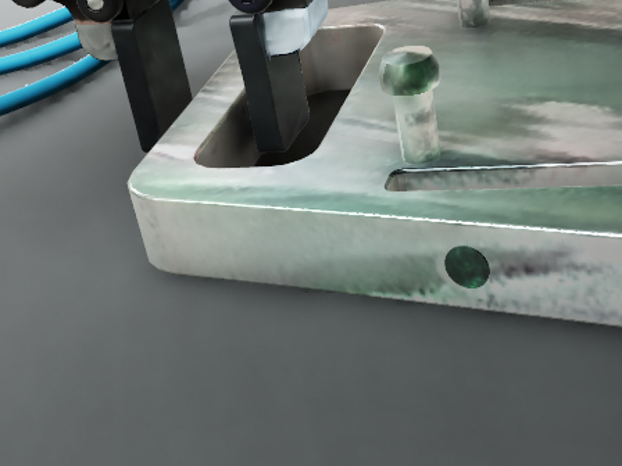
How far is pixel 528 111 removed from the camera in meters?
0.26

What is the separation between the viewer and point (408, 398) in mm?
211

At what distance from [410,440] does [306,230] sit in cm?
5.7

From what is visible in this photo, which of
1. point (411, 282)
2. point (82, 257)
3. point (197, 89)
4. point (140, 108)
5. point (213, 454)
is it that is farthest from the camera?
point (197, 89)

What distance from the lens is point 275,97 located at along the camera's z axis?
11.32 inches

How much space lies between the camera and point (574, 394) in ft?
0.67

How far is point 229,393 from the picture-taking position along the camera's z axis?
22.2 cm

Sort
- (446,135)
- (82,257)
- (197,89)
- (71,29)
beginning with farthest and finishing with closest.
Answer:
1. (71,29)
2. (197,89)
3. (82,257)
4. (446,135)

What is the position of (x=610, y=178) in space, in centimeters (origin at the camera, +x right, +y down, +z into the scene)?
(6.0, -1.1, 23.4)

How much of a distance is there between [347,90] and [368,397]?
0.490 feet

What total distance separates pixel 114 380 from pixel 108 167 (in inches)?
4.22

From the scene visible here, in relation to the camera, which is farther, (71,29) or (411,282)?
(71,29)

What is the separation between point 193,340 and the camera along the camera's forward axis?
240 millimetres

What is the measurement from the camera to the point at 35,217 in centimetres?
30.6

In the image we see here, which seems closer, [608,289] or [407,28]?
[608,289]

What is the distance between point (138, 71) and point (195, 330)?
84 millimetres

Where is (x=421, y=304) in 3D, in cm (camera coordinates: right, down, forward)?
(2.3, 1.5, 23.7)

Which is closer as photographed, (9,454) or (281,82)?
(9,454)

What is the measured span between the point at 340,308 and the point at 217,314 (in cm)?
2.7

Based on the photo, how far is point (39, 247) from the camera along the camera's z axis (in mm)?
290

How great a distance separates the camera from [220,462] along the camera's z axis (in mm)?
205

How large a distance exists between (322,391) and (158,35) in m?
0.13

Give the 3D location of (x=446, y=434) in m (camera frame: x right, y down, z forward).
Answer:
(0.024, 0.035, 0.201)
